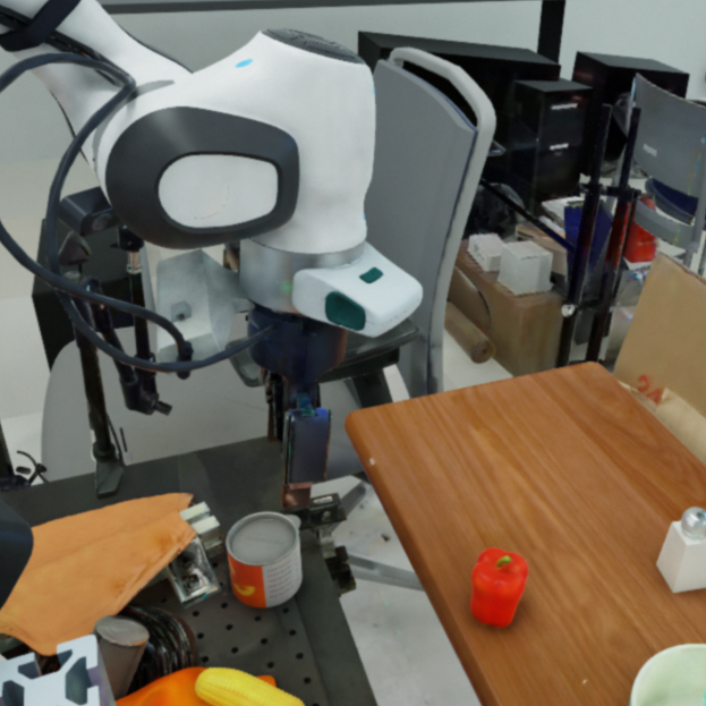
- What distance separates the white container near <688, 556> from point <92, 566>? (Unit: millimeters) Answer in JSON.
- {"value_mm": 524}
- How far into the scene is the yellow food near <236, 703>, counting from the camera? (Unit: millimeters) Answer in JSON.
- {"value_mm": 629}
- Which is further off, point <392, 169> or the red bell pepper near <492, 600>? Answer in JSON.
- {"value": "point <392, 169>"}
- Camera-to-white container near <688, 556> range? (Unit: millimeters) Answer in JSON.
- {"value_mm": 689}
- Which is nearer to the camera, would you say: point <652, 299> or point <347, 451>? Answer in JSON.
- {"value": "point <652, 299>"}
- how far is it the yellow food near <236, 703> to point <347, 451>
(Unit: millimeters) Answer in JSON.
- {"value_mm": 658}
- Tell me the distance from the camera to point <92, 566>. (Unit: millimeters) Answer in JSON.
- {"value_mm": 745}
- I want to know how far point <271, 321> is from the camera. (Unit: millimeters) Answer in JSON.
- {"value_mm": 578}
